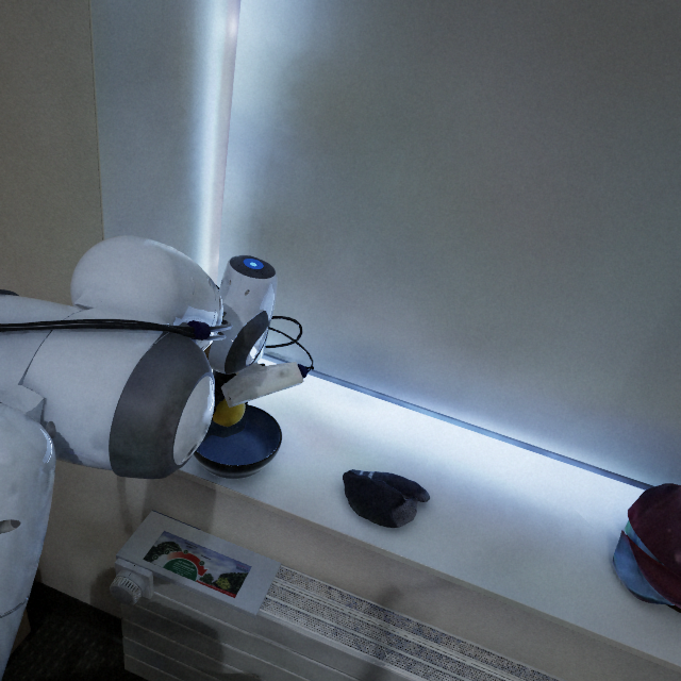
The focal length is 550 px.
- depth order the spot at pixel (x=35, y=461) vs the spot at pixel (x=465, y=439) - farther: the spot at pixel (x=465, y=439)
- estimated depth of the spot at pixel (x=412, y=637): 106cm
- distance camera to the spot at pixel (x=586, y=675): 102cm
